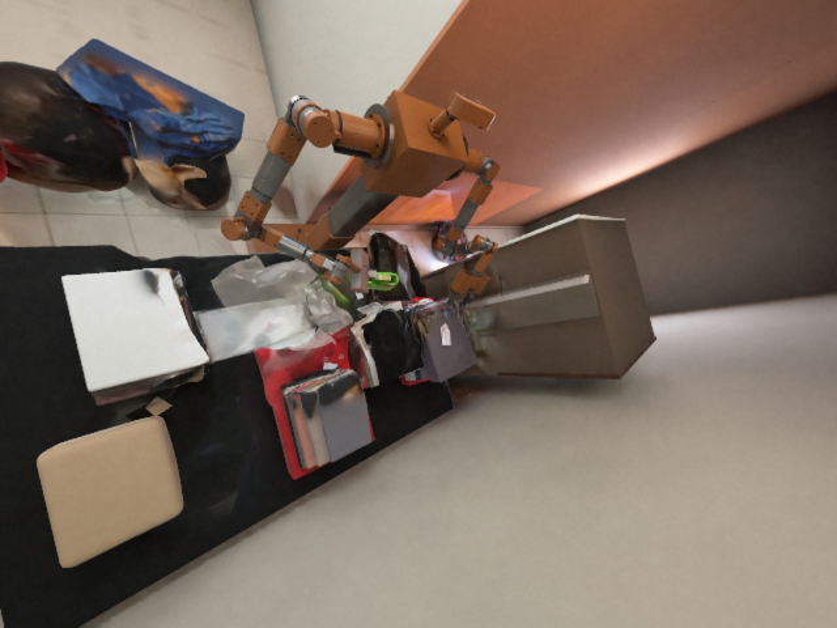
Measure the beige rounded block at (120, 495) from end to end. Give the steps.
Physical size ≈ 30.3 cm
Opposite edges: (91, 434), (139, 535)
Apparent size = sqrt((139 - 91)^2 + (535 - 434)^2) = 112 px
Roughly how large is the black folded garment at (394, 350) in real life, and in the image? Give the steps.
Physical size ≈ 29.6 cm
Opposite edges: (378, 314), (404, 373)
Apparent size = sqrt((404 - 378)^2 + (373 - 314)^2) = 64 px
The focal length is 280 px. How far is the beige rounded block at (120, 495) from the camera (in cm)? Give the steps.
Distance = focal length * physical size / apparent size = 280 * 30.3 / 112 = 75.8 cm
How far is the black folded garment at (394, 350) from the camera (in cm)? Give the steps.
Distance = focal length * physical size / apparent size = 280 * 29.6 / 64 = 129.5 cm
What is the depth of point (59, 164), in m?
1.32
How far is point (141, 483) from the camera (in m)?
0.79
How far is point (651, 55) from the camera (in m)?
1.28
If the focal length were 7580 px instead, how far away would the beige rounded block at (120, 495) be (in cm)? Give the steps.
Distance = focal length * physical size / apparent size = 7580 * 30.3 / 112 = 2050.7 cm
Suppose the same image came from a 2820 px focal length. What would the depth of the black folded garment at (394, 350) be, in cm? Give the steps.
Distance = focal length * physical size / apparent size = 2820 * 29.6 / 64 = 1304.2 cm
